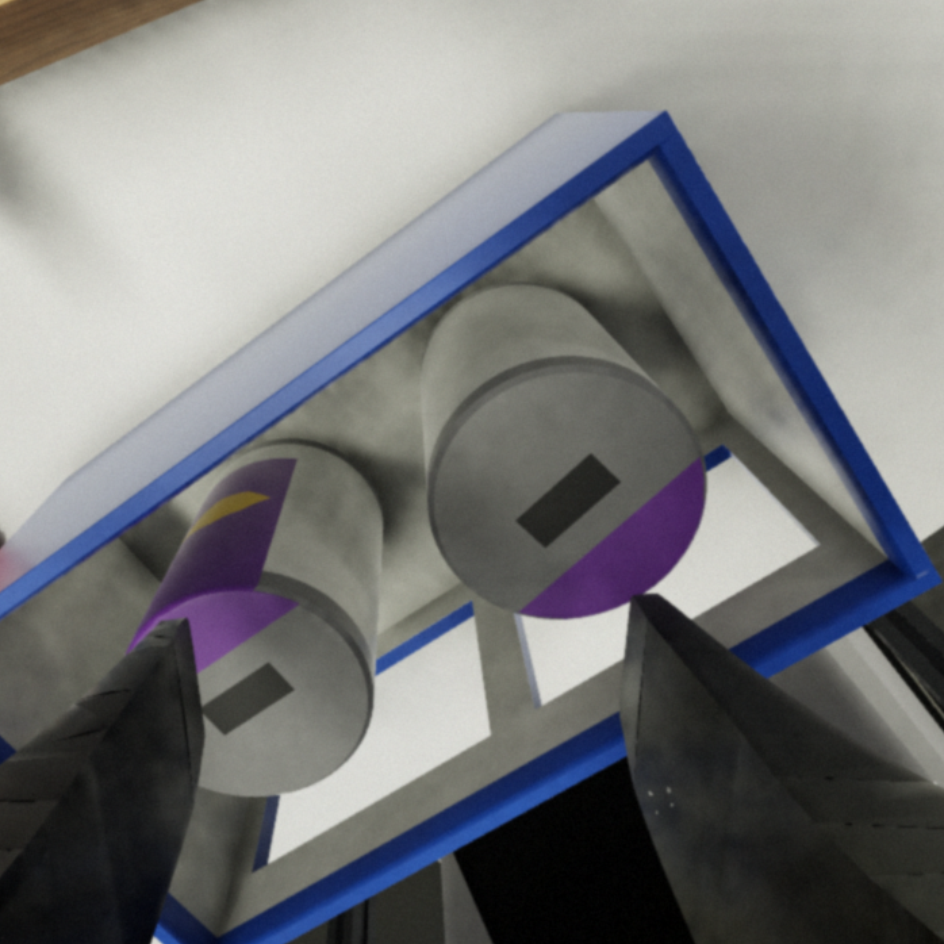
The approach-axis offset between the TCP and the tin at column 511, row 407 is 25 mm.
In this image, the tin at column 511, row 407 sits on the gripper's right.
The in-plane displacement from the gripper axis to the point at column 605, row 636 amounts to 55 mm right and 63 mm down.
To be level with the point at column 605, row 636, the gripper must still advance 103 mm.
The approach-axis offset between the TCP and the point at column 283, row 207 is 105 mm.
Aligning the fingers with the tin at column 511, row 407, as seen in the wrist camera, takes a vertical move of 29 mm up.
